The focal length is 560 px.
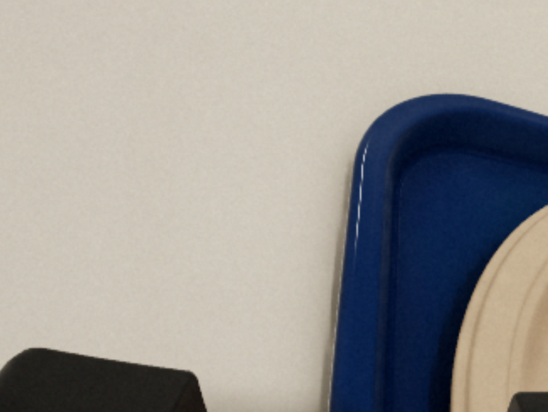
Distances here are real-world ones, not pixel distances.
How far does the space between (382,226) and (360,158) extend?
0.031 metres

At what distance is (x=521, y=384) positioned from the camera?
0.153 m

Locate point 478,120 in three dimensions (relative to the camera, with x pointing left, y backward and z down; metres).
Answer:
(-0.090, -0.236, -0.039)

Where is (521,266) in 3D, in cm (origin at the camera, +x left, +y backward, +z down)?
(-8.3, -17.4, 2.1)

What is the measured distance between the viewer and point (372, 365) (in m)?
0.157

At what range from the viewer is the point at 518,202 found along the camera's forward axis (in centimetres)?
22.5

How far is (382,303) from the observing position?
177mm

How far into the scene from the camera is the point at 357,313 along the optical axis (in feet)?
0.550

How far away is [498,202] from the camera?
22.3cm

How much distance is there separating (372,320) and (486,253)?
0.068 meters

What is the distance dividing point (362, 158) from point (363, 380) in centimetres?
8.7

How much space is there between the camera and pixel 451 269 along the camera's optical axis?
200 millimetres

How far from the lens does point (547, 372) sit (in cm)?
17.0

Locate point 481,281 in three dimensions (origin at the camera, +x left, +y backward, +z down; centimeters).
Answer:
(-6.7, -17.3, 2.5)

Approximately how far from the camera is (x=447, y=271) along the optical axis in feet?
0.653
